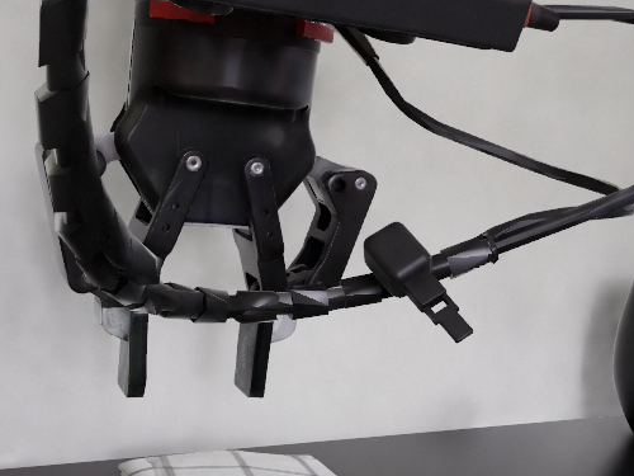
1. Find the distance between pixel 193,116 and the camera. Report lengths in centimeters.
~37.6 cm.
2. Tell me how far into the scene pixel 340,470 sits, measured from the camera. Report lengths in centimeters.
~51.1 cm.
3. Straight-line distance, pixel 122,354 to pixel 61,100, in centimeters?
~23.6 cm.
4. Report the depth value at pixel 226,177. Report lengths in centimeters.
~38.6 cm.
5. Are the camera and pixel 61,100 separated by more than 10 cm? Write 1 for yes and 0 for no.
1
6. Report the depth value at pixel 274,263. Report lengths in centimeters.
~39.7 cm.
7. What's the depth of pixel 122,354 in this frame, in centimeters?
~39.7 cm.
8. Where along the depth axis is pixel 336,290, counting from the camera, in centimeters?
~28.4 cm.
